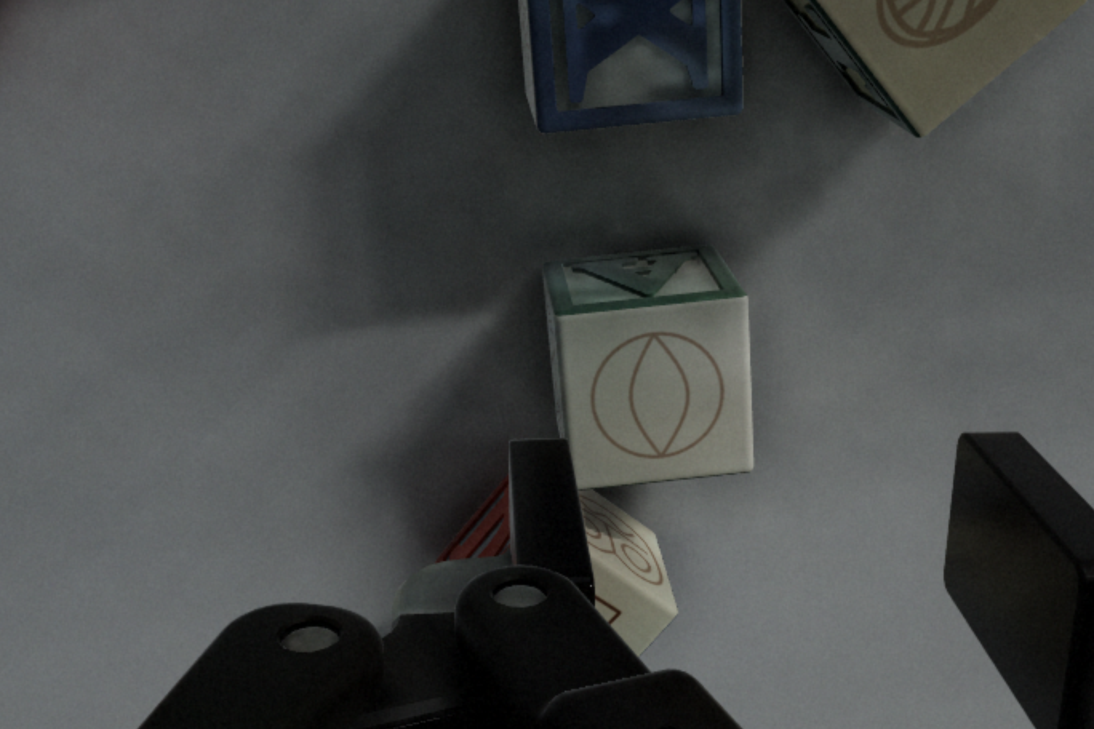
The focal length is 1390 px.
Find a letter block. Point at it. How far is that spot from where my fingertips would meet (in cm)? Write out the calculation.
Where the fingertips would meet: at (754, 507), depth ≈ 17.3 cm
Letter block: at (653, 39), depth ≈ 19.7 cm
Ahead = object depth - fingertip depth = 19.7 - 17.3 = 2.4 cm
Right of the fingertips ≈ -1.0 cm
Down from the fingertips ≈ -6.5 cm
Distance = √(ahead² + right² + down²) = √(2.4² + (-1.0)² + (-6.5)²) = 7.0 cm
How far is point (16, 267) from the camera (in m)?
0.24
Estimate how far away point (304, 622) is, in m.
0.12
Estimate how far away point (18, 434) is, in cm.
24.8
